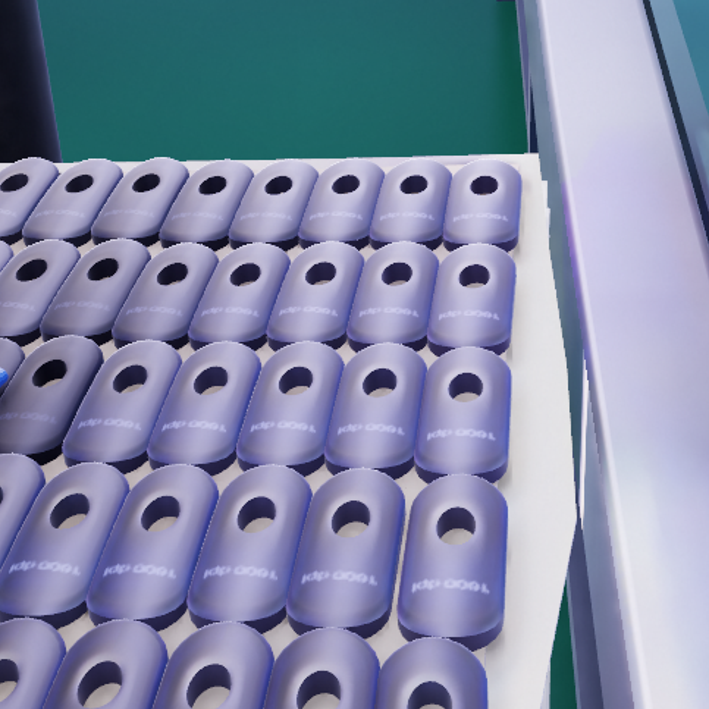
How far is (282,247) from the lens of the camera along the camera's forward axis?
0.500m

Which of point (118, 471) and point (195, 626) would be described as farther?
point (118, 471)

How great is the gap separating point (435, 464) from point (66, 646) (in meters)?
0.098

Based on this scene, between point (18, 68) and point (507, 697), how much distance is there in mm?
409

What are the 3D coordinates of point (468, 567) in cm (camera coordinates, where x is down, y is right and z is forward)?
(4.7, 2.5, 36.0)

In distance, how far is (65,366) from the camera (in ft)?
1.462

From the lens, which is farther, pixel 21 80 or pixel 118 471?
pixel 21 80

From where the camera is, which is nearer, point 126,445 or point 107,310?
point 126,445

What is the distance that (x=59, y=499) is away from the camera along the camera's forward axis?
392mm

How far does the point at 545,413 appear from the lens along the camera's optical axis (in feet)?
1.390

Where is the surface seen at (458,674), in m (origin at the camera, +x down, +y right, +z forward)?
(0.065, 0.021, 0.333)

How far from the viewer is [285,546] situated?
372mm

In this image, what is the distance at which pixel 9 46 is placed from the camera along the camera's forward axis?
65.1 cm

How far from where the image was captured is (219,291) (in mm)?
472

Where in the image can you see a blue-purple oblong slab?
[50,561]

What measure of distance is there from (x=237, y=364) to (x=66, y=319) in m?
0.059

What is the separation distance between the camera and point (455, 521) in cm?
38.1
